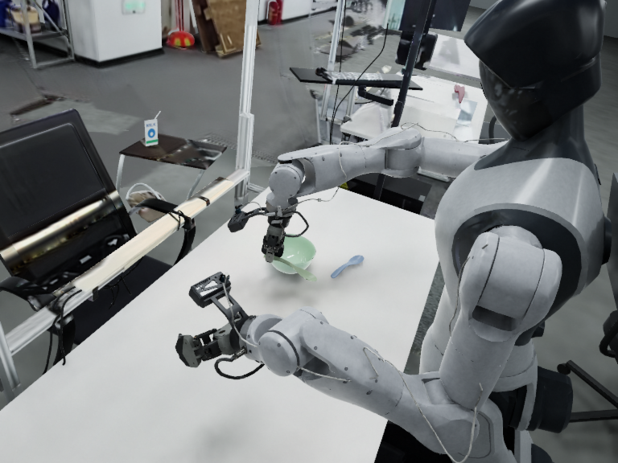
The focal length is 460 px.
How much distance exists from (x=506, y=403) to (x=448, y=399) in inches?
12.08

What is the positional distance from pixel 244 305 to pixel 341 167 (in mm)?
475

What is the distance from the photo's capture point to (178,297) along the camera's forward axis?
50.03 inches

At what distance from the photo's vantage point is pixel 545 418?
1.00m

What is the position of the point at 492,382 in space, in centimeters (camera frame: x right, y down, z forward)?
(29.4, 24.1, 73.6)

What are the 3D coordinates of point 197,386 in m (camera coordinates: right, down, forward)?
(-0.255, 0.354, 1.052)

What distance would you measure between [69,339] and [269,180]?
0.77 meters

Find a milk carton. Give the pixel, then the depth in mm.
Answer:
(149, 125), 2120 mm

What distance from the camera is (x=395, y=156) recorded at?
1.17 m

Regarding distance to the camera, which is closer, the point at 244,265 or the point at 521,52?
the point at 521,52

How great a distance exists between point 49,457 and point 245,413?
38.0 centimetres

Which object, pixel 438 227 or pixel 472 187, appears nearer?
pixel 472 187

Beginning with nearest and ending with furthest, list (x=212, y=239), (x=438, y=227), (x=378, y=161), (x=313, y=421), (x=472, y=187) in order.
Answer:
(x=472, y=187)
(x=438, y=227)
(x=313, y=421)
(x=378, y=161)
(x=212, y=239)

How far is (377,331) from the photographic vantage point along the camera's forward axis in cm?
128.0

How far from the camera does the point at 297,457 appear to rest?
0.95 m

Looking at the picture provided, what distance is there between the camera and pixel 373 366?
0.72m

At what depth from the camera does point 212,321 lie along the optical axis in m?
1.22

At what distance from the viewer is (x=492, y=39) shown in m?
0.71
